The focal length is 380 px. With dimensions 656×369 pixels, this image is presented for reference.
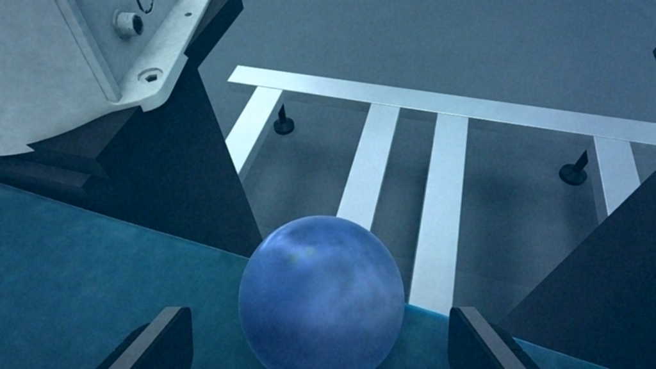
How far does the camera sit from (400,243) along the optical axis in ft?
3.288

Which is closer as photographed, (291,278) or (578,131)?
(291,278)

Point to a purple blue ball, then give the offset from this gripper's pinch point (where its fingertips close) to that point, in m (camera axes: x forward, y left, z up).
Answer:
[314, 266], offset (-0.012, 0.002, 0.023)

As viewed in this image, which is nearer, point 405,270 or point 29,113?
point 29,113

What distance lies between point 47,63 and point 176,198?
0.477 feet

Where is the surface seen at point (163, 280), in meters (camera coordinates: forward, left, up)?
(0.186, 0.081, -0.048)

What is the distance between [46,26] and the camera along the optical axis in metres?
0.195

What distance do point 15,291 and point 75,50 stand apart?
12.9 cm

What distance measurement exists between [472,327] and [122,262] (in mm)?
170

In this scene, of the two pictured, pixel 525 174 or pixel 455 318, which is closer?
pixel 455 318

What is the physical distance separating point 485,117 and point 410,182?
10.78 inches

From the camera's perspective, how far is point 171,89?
0.257 metres

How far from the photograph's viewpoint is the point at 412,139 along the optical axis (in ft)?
4.020

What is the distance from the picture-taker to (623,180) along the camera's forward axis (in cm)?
84.9

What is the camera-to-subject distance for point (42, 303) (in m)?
0.182

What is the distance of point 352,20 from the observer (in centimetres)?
167.1

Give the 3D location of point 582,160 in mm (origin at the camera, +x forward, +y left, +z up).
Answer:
(1042, -700, 66)

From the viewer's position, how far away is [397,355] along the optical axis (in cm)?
16.1
